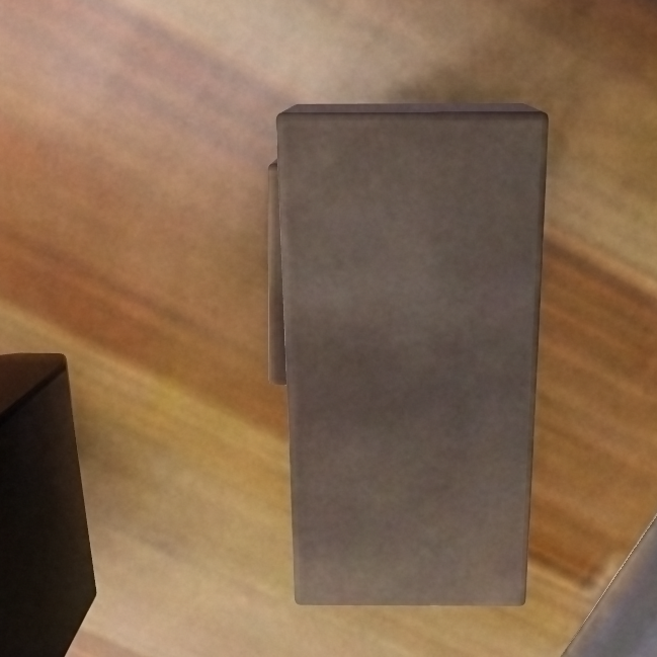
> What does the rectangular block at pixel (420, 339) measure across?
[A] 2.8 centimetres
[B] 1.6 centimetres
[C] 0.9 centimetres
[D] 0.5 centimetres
A
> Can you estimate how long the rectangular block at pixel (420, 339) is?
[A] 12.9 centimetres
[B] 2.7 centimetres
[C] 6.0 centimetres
C
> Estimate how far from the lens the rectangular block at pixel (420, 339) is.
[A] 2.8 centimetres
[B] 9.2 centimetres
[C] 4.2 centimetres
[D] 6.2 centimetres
B
